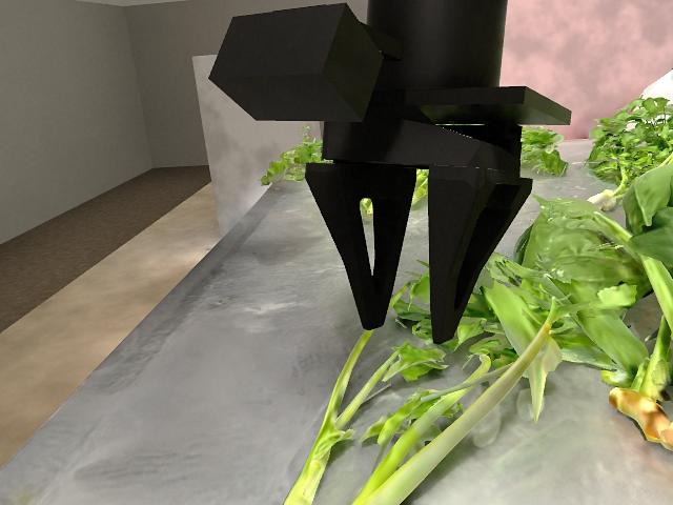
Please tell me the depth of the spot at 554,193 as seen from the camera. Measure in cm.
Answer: roughly 54.7 centimeters
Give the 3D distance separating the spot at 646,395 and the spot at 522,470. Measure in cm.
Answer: roughly 6.3 centimeters
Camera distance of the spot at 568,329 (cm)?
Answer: roughly 26.1 centimeters
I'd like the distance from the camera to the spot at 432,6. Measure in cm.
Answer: roughly 21.6 centimeters
